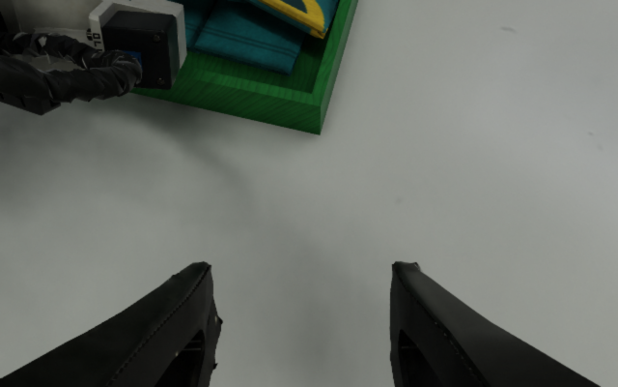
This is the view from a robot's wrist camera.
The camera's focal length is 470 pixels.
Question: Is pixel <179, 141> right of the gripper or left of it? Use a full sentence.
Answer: In the photo, pixel <179, 141> is found to the left of the gripper.

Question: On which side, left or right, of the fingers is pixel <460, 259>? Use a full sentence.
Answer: Compared with the jaws, pixel <460, 259> is off to the right.

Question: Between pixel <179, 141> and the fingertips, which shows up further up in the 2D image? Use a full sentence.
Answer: In the 2D image, pixel <179, 141> appears further up.

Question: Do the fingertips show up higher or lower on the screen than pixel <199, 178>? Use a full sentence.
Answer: The fingertips are lower in the picture.

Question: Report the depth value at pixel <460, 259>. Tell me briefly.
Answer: The camera sees pixel <460, 259> at a depth of 31 cm.

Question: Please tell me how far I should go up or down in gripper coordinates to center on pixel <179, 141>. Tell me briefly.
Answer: It's 6 cm down.

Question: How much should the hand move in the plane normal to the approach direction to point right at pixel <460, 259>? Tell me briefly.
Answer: Shift 10 cm to the right and 12 cm down.

